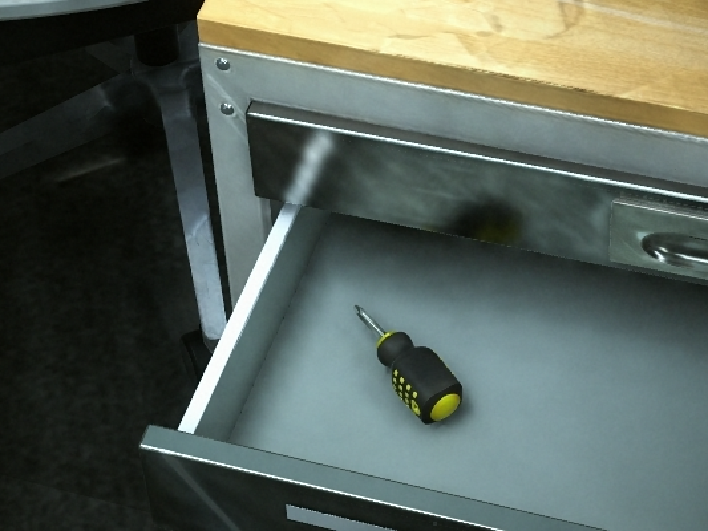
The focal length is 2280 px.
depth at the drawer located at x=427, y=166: 4.4 ft
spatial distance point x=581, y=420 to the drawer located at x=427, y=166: 0.6 ft
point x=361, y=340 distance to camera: 4.7 ft
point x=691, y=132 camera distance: 4.2 ft
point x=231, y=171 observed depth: 4.6 ft
